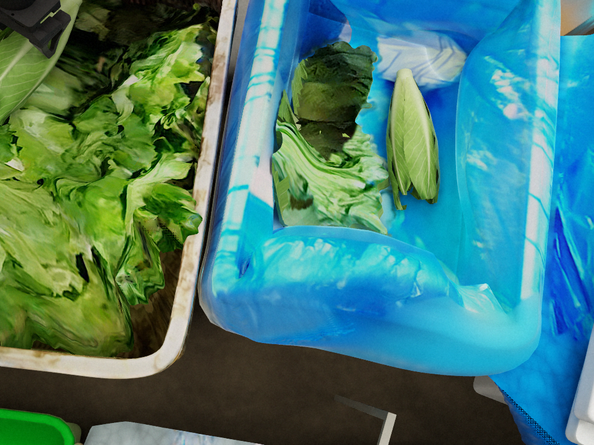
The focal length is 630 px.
<question>Distance of the surface at 327,77 from the lens (cm)?</question>
<answer>Close to 106.4 centimetres.</answer>
<question>Using depth, how far is the surface at 192,96 from the surface at 140,385 (cm)?</question>
<answer>My estimate is 74.8 centimetres.</answer>
<question>What is the depth value of the surface at 241,262 (cm)?</question>
<answer>Looks like 83.0 centimetres.</answer>
<question>The surface at 192,96 or the surface at 140,385: which one is nearer the camera?</question>
<answer>Pretty sure it's the surface at 192,96.</answer>
<question>Is the surface at 187,262 more distant from the camera than 170 centimetres?</question>
<answer>no</answer>
<question>Report the depth value at the surface at 319,405. Use cm.</question>
<answer>147.3 centimetres.</answer>
<question>Estimate depth: the surface at 475,423. Use cm.</question>
<answer>Approximately 149.9 centimetres.</answer>
<question>For the log: distance between the surface at 187,262 and the surface at 241,262 (cm)?</question>
<answer>Best guess: 9.6 centimetres.</answer>
